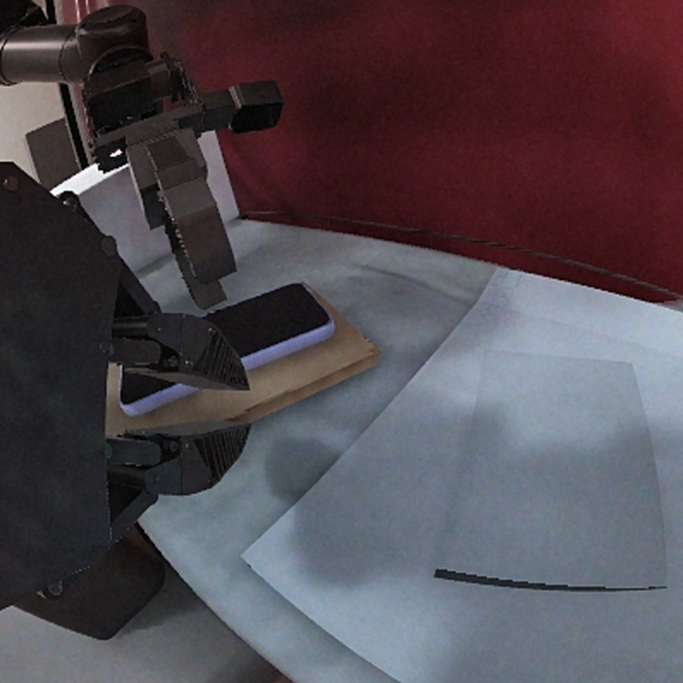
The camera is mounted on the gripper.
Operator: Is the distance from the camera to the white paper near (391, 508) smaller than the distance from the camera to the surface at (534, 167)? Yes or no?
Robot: Yes.
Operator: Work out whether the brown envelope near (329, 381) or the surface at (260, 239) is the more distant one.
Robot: The surface at (260, 239).
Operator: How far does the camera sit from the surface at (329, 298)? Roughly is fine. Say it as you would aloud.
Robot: Thirty-three centimetres.
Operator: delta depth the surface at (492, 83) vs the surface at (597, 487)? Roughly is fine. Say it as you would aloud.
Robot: Twenty-three centimetres.
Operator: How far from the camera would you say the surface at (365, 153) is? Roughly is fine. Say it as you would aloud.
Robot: Fifty-seven centimetres.
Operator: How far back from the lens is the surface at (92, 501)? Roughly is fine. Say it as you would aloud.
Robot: Six centimetres.
